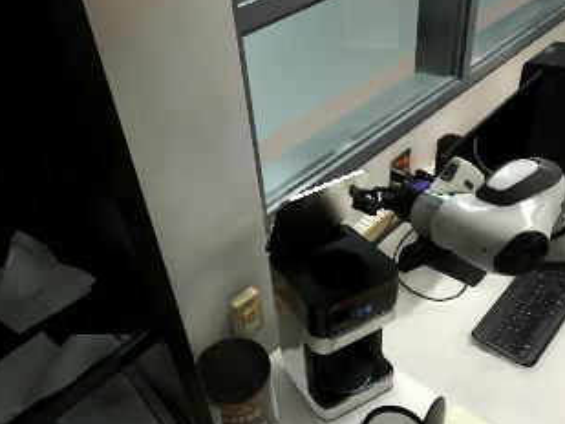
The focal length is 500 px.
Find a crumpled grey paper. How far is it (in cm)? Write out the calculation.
Location: (24, 276)
Edge pixels: (2, 323), (52, 252)
Span in the image = √((52 − 2)² + (323 − 252)²) = 87 px
Real span ≈ 12.2 cm
Distance from the camera = focal length × real span ÷ span in the image = 500 × 12.2 ÷ 87 = 70.1 cm
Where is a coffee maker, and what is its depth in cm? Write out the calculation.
Location: (326, 264)
Edge pixels: (274, 305), (398, 288)
Span in the image = √((398 − 274)² + (305 − 288)²) = 125 px
Real span ≈ 26.2 cm
Distance from the camera = focal length × real span ÷ span in the image = 500 × 26.2 ÷ 125 = 104.8 cm
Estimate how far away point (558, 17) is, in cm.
211.6
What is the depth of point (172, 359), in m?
0.61
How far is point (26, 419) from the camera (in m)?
0.52
